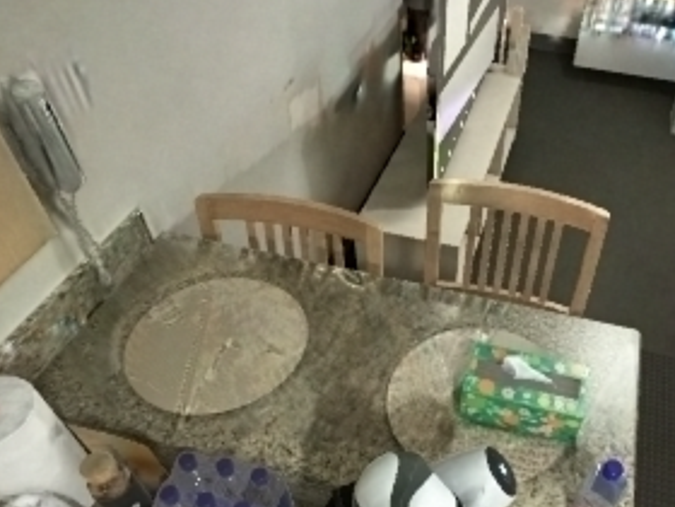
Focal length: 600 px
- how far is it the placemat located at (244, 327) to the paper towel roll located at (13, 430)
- about 46.2cm
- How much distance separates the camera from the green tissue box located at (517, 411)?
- about 104.5cm
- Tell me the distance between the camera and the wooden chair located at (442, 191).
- about 156.2cm
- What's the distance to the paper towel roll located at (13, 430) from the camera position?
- about 102.5cm
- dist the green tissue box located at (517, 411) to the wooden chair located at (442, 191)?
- about 68.5cm
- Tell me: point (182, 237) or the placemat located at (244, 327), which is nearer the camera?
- the placemat located at (244, 327)
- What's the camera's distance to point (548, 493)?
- about 98.8cm
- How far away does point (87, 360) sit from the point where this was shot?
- about 133.9cm
